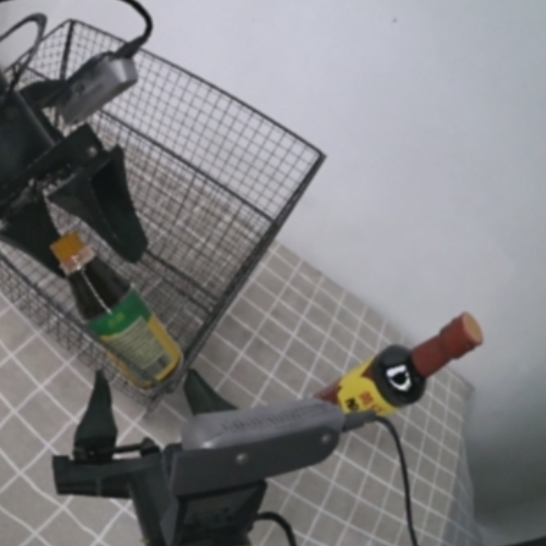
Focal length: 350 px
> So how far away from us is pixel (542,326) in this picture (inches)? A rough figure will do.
Pixel (542,326) sits about 20 inches away.
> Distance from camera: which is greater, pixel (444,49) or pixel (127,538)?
My answer is pixel (444,49).
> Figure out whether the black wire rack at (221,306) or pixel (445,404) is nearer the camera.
The black wire rack at (221,306).
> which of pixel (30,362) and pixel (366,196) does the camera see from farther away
Pixel (366,196) is farther.
